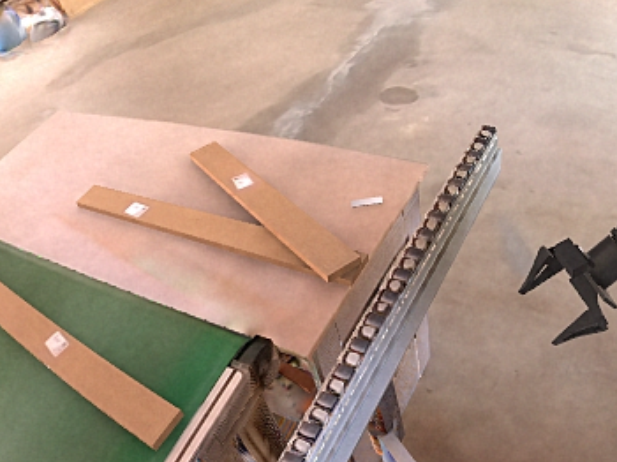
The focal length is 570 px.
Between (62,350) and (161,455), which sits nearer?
(161,455)

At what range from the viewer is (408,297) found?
2.934 ft

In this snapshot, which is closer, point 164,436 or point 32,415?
point 164,436

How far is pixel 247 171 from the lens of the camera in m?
1.434

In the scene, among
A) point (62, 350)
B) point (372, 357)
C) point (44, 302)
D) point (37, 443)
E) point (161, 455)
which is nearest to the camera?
point (372, 357)

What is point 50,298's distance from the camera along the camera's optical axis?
125.6cm

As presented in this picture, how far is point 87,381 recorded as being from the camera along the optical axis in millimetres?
1026

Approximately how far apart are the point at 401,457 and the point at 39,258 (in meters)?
1.036

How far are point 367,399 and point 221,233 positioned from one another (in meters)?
0.604

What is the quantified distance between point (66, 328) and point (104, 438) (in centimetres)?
31.7

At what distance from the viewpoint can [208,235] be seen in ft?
4.242

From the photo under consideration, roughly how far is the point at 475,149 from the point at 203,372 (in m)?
0.679

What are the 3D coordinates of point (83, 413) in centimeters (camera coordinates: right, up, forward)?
(-43.7, -32.5, 99.6)

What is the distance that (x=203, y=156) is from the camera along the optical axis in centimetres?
154.1

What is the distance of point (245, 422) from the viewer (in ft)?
3.332

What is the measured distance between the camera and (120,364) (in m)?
1.066

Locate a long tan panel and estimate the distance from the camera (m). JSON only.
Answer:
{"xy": [265, 208], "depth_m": 1.295}

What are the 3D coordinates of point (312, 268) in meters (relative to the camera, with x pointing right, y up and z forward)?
(0.009, -0.075, 1.137)
